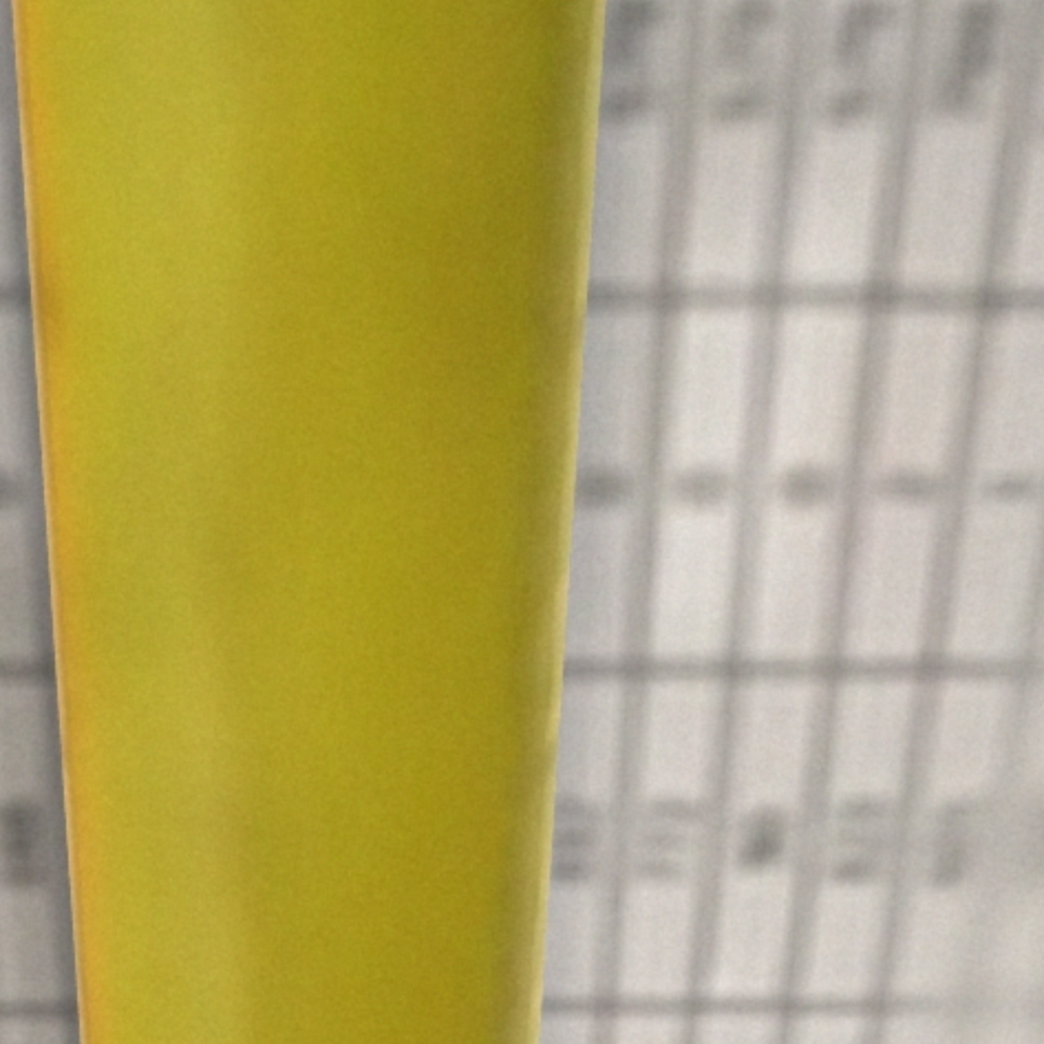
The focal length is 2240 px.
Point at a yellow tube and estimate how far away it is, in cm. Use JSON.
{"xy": [263, 650], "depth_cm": 7.0}
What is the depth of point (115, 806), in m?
0.075
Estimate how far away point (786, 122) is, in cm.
7.8
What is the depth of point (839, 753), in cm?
9.1
